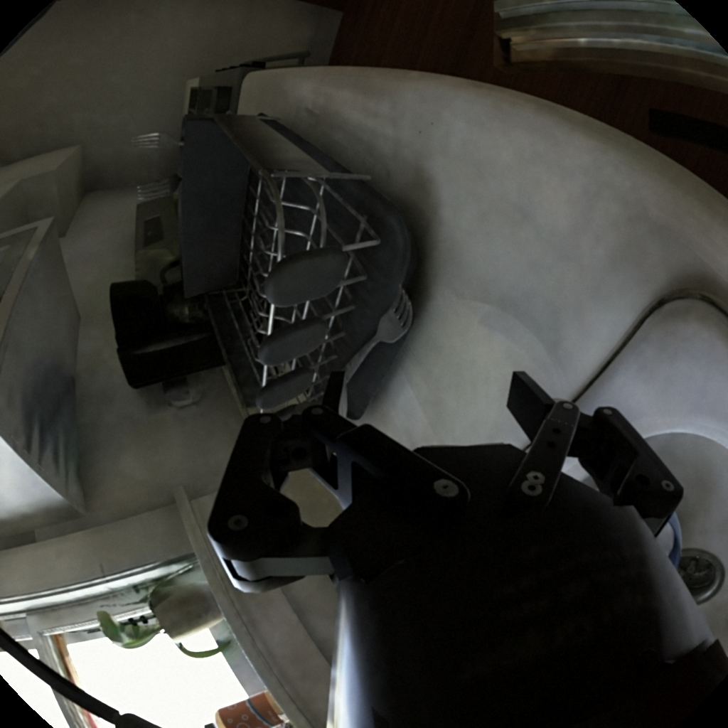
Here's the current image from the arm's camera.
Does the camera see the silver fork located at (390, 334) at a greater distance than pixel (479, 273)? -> yep
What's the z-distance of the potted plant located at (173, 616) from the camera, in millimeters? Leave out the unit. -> 334
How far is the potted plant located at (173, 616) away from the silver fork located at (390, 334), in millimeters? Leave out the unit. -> 513
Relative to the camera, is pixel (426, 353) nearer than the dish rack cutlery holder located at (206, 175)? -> yep
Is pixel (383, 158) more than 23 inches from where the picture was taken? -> nope
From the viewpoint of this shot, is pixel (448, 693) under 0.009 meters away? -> nope
